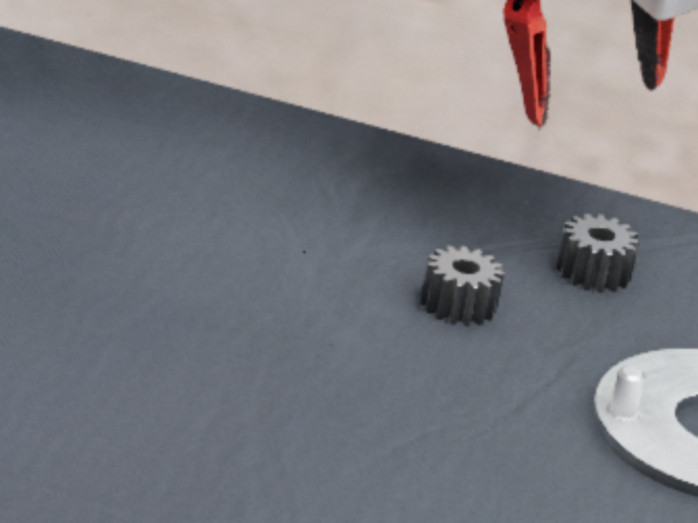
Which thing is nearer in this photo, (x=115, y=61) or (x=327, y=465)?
(x=327, y=465)

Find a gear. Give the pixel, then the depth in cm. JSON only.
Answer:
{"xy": [591, 264], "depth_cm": 293.5}

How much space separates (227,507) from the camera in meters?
2.71

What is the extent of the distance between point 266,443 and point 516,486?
13.1 centimetres

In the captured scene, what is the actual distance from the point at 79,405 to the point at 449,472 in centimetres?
19.5

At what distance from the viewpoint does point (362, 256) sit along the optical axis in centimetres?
293.6

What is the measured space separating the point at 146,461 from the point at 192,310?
0.15m

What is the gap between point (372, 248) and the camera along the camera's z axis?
9.665 feet

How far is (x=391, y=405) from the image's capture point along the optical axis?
2.81m

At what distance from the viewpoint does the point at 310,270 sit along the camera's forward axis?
114.74 inches

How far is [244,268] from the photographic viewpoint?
9.530 feet

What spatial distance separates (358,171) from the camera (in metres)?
3.02

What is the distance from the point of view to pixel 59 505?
268.2 centimetres

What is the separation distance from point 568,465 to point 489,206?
0.848 ft

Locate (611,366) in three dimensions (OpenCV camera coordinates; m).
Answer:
(0.142, 0.057, 2.881)

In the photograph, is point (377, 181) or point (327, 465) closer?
point (327, 465)

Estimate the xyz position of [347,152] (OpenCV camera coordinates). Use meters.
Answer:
(-0.001, -0.062, 3.031)
